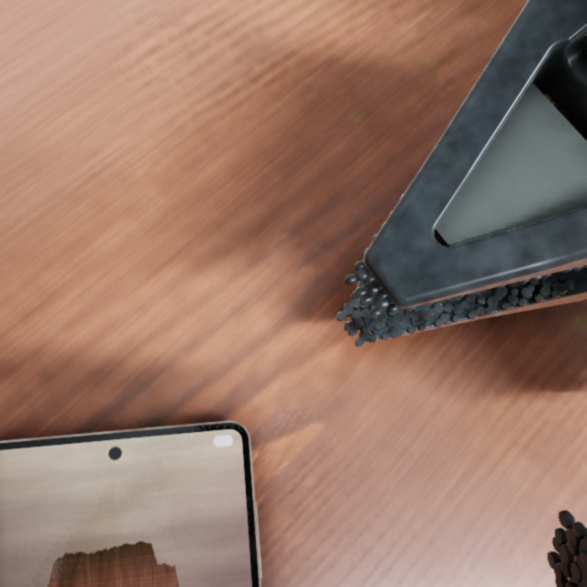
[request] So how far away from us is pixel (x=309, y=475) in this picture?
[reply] 17.1 cm
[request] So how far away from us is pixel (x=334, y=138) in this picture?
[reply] 20.8 cm
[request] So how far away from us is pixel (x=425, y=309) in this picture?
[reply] 16.1 cm
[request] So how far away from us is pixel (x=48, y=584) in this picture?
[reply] 14.5 cm
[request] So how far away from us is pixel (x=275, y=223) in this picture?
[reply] 19.4 cm
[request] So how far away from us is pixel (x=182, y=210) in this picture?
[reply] 19.1 cm
